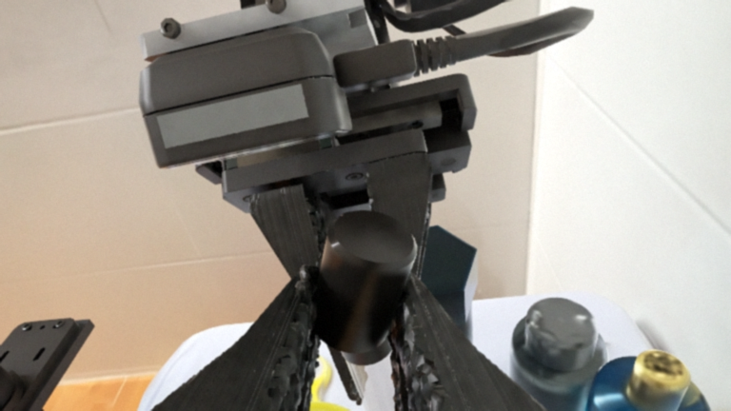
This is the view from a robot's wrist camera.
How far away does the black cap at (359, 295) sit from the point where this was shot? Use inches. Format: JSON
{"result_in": 3.3}
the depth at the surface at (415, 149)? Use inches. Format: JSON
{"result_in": 5.6}
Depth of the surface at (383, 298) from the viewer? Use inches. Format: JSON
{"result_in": 3.3}
